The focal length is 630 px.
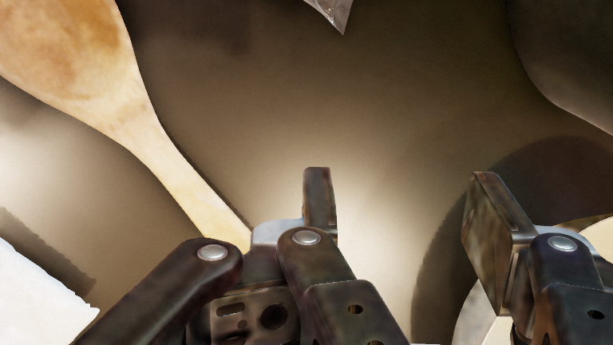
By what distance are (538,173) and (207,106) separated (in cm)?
19.9

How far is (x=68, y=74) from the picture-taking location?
8.55 inches

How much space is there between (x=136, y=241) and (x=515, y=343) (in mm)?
164

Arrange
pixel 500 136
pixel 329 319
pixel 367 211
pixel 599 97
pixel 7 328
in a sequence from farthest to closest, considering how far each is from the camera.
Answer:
pixel 500 136 > pixel 367 211 > pixel 599 97 > pixel 7 328 > pixel 329 319

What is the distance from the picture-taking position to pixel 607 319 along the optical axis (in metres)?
0.103

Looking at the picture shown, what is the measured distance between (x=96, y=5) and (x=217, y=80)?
54 mm

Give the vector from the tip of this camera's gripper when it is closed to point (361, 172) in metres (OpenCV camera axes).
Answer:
(0.001, -0.007, 0.120)

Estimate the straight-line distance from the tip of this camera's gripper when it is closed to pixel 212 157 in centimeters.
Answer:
10.5

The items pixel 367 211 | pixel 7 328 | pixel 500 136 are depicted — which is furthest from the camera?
pixel 500 136

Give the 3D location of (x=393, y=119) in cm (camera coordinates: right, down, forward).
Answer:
(4.0, -2.5, 29.3)

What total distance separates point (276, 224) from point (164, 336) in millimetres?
48

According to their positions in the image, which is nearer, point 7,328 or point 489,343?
point 7,328

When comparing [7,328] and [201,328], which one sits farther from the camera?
[7,328]

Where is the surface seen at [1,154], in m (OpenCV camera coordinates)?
(-0.106, -0.006, 0.221)

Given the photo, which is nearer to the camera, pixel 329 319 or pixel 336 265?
pixel 329 319

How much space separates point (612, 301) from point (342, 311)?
47mm

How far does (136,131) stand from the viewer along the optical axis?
232 mm

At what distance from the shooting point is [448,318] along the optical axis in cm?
35.9

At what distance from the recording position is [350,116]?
0.282 m

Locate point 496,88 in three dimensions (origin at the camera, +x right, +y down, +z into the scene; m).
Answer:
(0.095, -0.042, 0.316)

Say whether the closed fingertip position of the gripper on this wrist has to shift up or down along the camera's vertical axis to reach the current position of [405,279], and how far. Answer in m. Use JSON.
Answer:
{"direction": "down", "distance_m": 0.049}

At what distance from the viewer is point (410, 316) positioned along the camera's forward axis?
0.344 meters

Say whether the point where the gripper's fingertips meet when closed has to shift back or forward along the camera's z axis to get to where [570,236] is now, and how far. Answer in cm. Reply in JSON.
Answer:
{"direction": "back", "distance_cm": 3.9}

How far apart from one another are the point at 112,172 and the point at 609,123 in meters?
0.213

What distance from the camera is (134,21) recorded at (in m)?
0.226

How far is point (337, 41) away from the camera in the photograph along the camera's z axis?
0.266 metres

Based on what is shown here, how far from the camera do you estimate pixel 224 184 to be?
0.265 m
